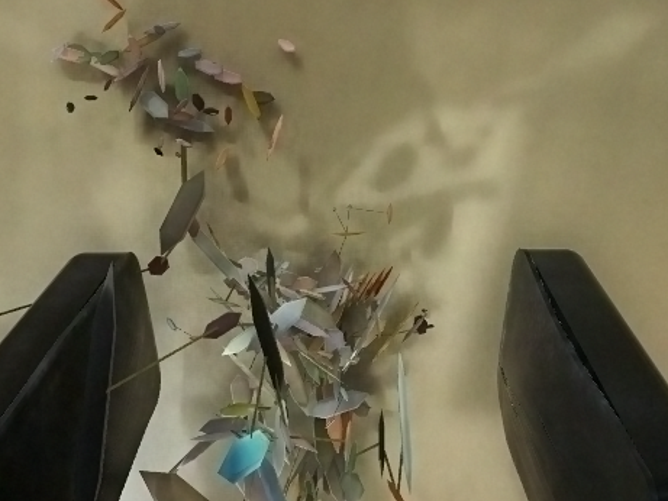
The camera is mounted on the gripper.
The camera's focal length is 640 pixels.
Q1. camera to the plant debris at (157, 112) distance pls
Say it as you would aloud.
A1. Eighty-five millimetres

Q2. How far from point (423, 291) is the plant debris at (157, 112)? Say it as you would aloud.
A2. Forty-five millimetres

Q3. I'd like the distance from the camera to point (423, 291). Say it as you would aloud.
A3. Ninety-five millimetres

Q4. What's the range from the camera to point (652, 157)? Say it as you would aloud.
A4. Eighty-nine millimetres

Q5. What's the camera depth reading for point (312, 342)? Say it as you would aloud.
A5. Ninety-one millimetres

